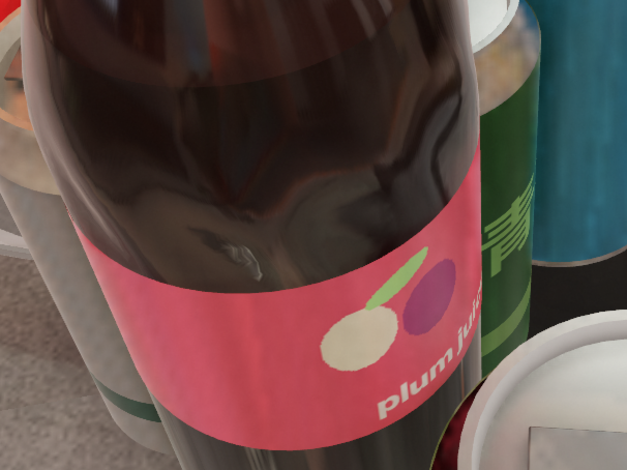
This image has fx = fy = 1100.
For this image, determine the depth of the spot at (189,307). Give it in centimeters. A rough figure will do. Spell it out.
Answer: Fifteen centimetres
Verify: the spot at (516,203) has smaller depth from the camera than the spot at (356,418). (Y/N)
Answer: N
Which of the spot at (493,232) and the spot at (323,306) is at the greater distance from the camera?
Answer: The spot at (493,232)
